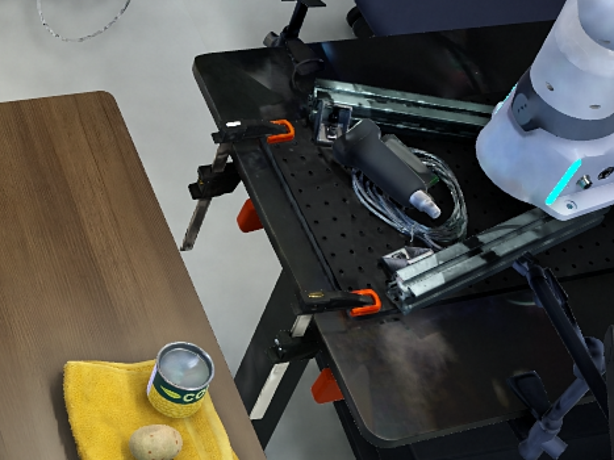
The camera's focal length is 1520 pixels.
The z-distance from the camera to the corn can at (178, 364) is one hundred sixty-seven centimetres.
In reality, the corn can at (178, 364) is six centimetres wide.
